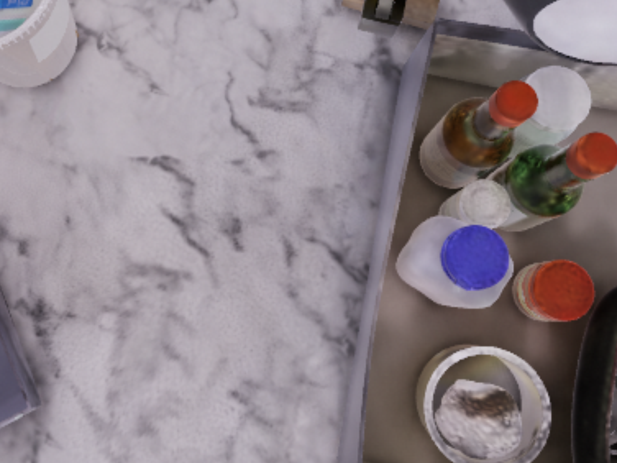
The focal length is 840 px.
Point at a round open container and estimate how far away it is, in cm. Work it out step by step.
Location: (486, 399)
Edges: (435, 442), (534, 372)
Size in pixels = √((534 - 435)² + (442 - 372)²) = 121 px
Actual size ≈ 8.2 cm
Distance = focal length · actual size / size in pixels = 840 · 8.2 / 121 = 56.9 cm
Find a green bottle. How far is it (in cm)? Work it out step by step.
Location: (548, 196)
Edges: (523, 150), (551, 219)
Size in pixels = √((551 - 523)² + (219 - 150)²) = 74 px
Actual size ≈ 4.9 cm
Distance = focal length · actual size / size in pixels = 840 · 4.9 / 74 = 55.6 cm
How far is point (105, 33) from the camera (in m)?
0.699
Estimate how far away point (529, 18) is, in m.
0.366
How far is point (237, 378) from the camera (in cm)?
63.2
